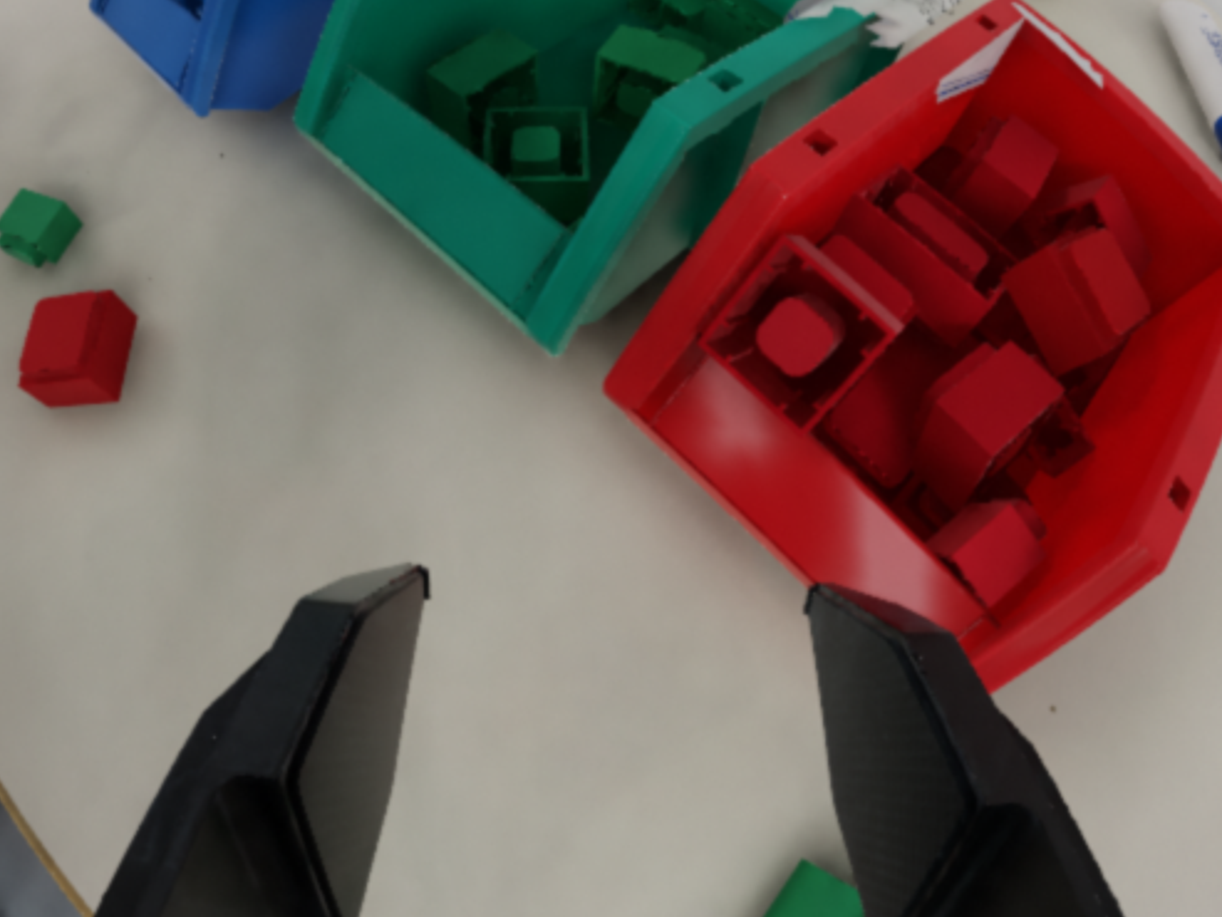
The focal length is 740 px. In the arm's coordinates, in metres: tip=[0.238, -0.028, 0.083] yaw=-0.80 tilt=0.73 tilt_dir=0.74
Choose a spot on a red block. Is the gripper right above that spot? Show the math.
Red block: pixel (801, 353)
Going straight down, the gripper lands at: (586, 648)
Offset right in the picture: about 0.039 m
Offset up in the picture: about 0.059 m
Picture right, in the arm's axes = (cos(yaw), sin(yaw)) = (cos(-0.80), sin(-0.80)) = (0.697, -0.717)
Picture up, in the arm's axes = (-sin(yaw), cos(yaw)) = (0.717, 0.697)
Move = offset right * picture right + offset up * picture up = 0.039 * (0.697, -0.717) + 0.059 * (0.717, 0.697) = (0.069, 0.013) m
Target = tip + move = (0.238, -0.028) + (0.069, 0.013) = (0.307, -0.015) m
Length of the move = sqrt(0.069^2 + 0.013^2) = 0.070 m
Lined up (within 0.02 m)? 0.070 >= 0.02, so no
